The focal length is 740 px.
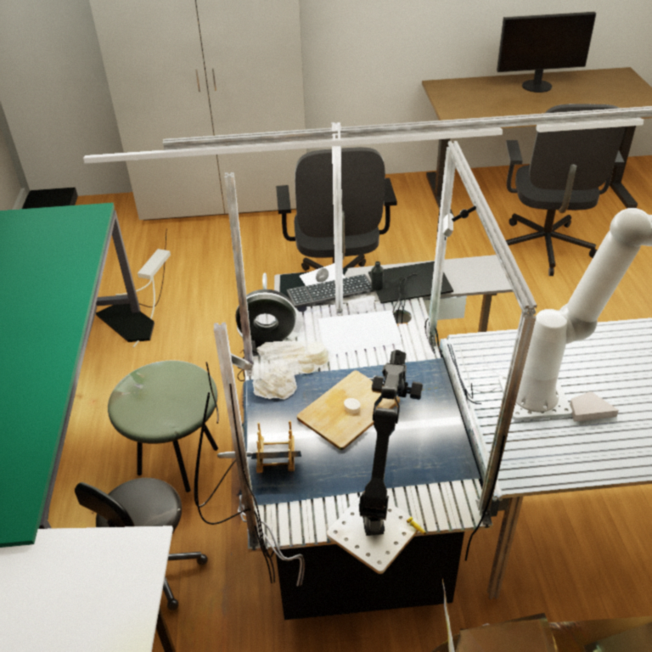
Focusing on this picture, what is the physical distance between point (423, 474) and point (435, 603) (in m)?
0.644

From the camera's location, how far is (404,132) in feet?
8.934

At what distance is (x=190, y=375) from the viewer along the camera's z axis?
3375 millimetres

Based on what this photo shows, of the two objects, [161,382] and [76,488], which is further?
[161,382]

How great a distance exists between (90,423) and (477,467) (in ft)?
6.932

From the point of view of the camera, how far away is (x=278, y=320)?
9.786 feet

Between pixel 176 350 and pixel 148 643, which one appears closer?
pixel 148 643

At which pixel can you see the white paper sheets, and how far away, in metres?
(334, 338), 3.114 metres

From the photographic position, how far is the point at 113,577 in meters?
2.326

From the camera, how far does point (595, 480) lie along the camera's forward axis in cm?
246.8

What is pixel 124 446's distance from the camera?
12.014 feet

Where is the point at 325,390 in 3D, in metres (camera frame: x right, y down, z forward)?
(-0.002, 0.252, 2.892)

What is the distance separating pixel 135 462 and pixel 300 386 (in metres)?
1.148

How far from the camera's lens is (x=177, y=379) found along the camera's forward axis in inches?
132.27

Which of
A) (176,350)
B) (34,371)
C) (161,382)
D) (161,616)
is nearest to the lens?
(161,616)

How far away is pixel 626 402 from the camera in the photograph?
8.914 feet

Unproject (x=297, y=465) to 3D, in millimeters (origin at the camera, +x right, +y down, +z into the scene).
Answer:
(-101, 495, 2614)

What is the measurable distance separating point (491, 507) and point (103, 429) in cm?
211.8
